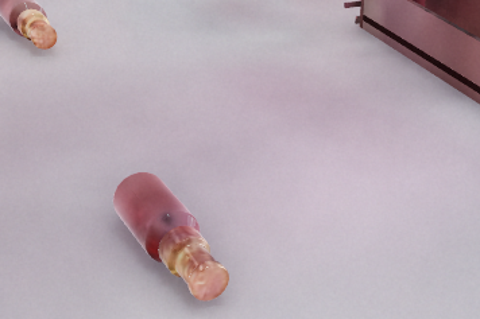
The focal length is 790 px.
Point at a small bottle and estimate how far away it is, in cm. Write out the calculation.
Location: (146, 198)
Edges: (149, 256), (194, 216)
Span in the image = sqrt((194 - 149)^2 + (256 - 216)^2) = 60 px
Physical span: about 1.9 cm
Depth = focal length * physical span / span in the image = 790 * 1.9 / 60 = 25.0 cm
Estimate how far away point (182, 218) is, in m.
0.252
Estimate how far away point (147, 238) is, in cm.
24.9
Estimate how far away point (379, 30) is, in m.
0.442
